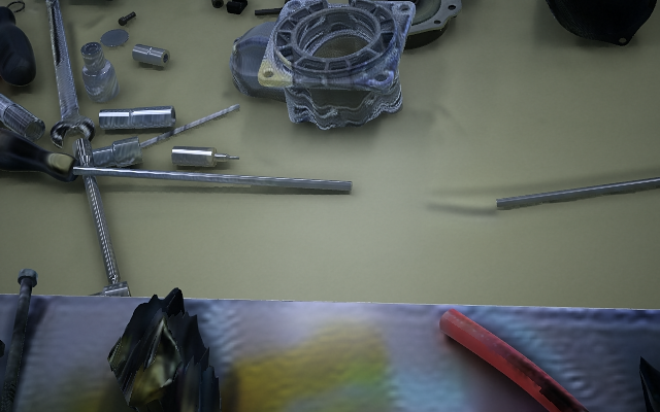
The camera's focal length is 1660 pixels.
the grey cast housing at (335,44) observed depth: 1.111 metres
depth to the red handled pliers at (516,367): 0.819 metres
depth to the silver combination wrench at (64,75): 1.157 metres
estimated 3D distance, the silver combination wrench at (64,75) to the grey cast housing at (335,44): 0.195 metres
